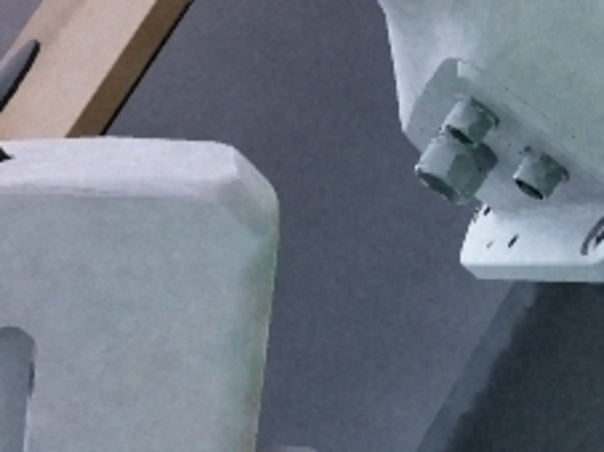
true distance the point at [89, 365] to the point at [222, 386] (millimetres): 23
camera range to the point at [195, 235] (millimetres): 495
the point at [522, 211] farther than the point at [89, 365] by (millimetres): 530
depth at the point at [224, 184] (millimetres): 496
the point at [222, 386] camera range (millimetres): 501
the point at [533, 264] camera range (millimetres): 989
